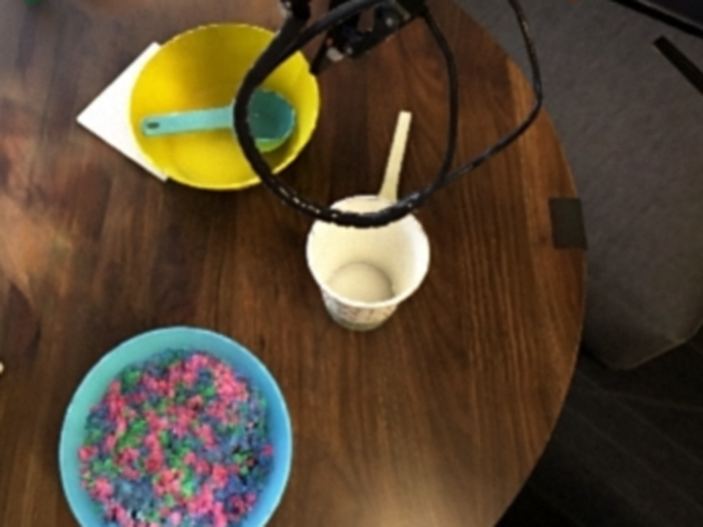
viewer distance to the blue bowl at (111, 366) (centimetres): 55.2
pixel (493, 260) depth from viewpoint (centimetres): 66.3
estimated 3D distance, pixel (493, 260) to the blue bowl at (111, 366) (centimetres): 34.2
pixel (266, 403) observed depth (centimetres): 56.6
